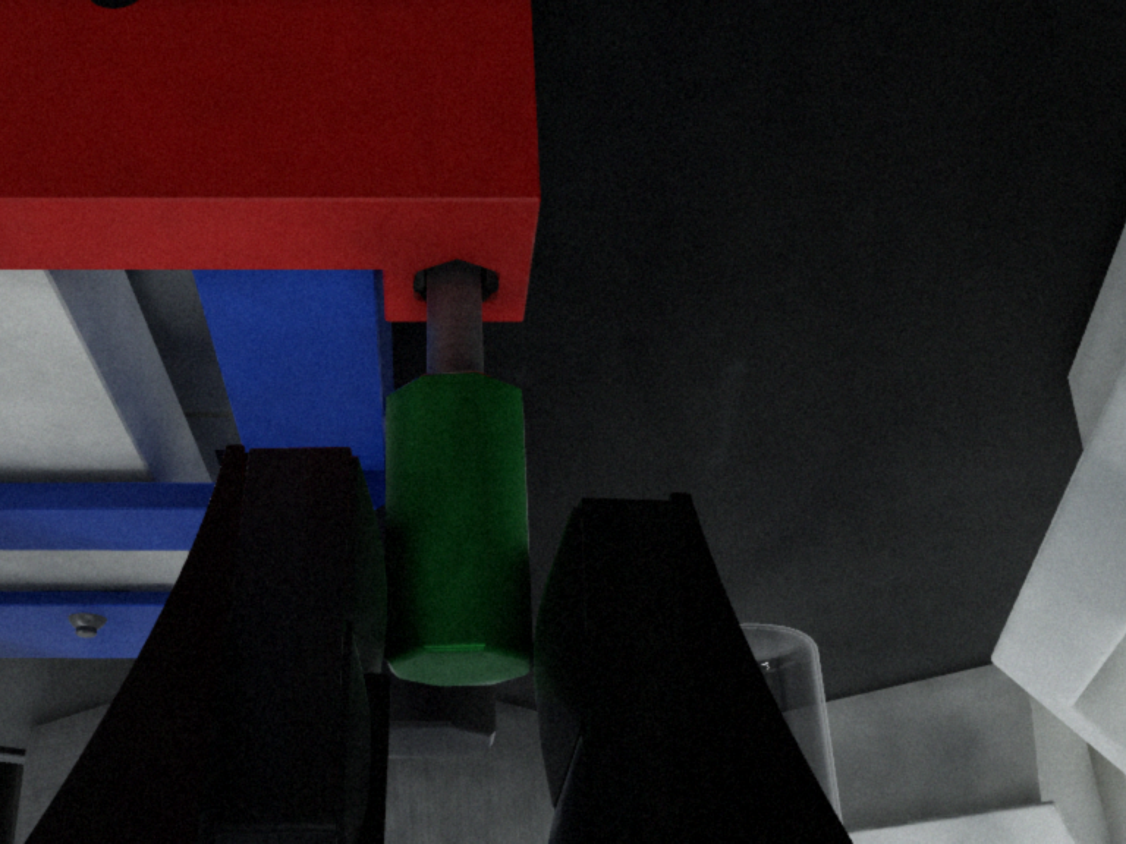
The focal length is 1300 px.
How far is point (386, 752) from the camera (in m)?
0.11
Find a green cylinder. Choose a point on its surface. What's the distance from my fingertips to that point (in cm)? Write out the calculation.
Where the fingertips would meet: pixel (461, 523), depth ≈ 13.1 cm
Green cylinder: pixel (455, 428), depth ≈ 12.8 cm
Forward = object depth - fingertip depth = 12.8 - 13.1 = -0.3 cm
Right of the fingertips ≈ -0.1 cm
Down from the fingertips ≈ -1.0 cm
Straight-line distance = √(forward² + right² + down²) = √((-0.3)² + (-0.1)² + (-1.0)²) = 1.0 cm
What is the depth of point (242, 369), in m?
0.17
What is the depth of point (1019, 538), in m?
0.34
